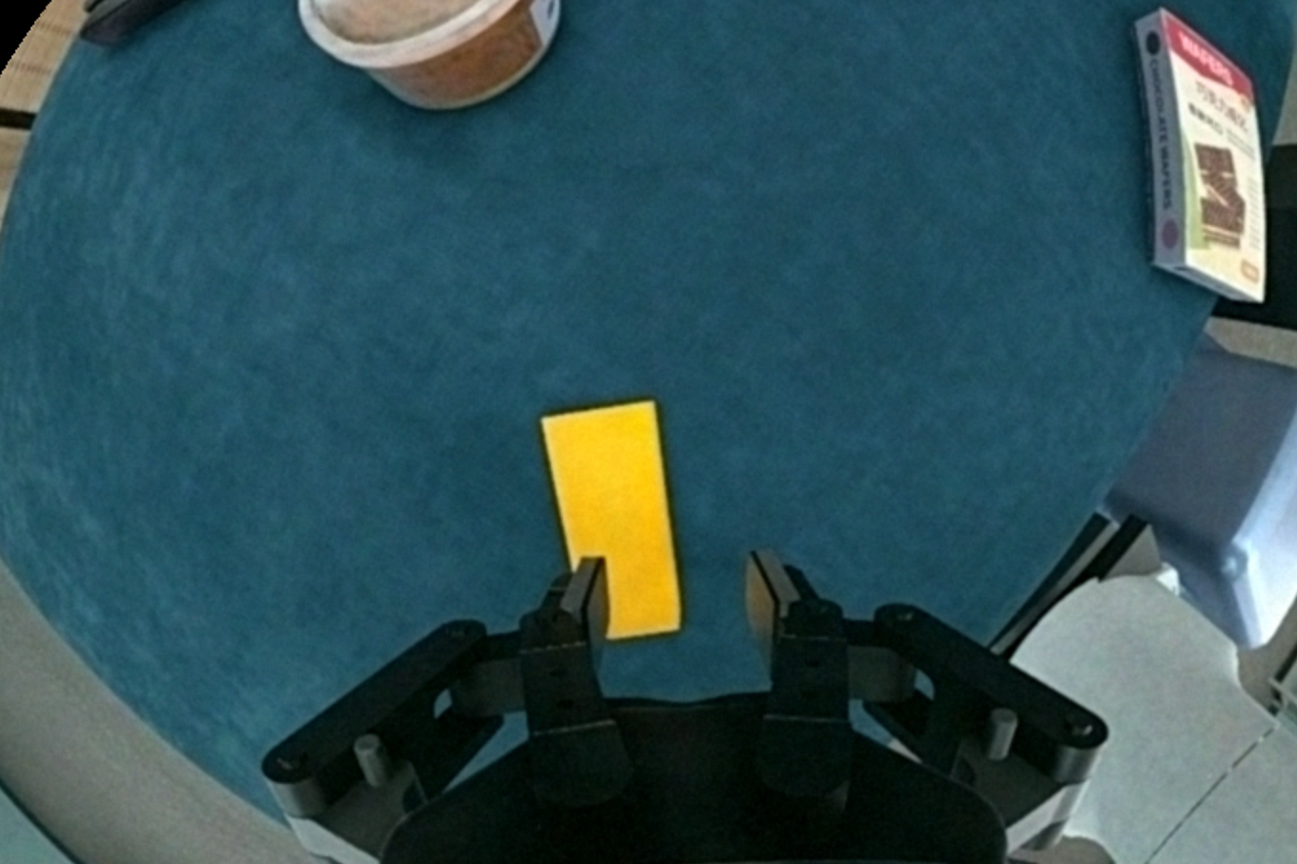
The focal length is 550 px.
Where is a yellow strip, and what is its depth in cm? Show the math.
Position in the image: (615, 462)
Opposite edges: (564, 530), (667, 515)
Apparent size = √((667 − 564)² + (530 − 515)²) = 104 px
Actual size ≈ 4.3 cm
Distance from the camera = focal length × actual size ÷ apparent size = 550 × 4.3 ÷ 104 = 22.7 cm
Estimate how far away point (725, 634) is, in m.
0.248
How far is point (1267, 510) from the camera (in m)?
0.242
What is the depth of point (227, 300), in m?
0.179
